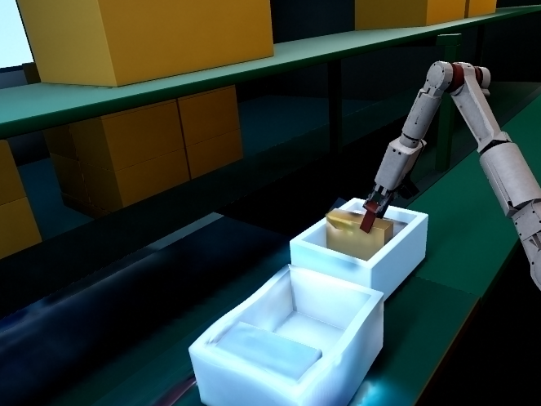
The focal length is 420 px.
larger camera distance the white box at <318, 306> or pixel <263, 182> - pixel <263, 182>
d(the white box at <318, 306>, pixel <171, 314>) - 0.31 metres
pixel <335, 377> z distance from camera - 0.58 metres
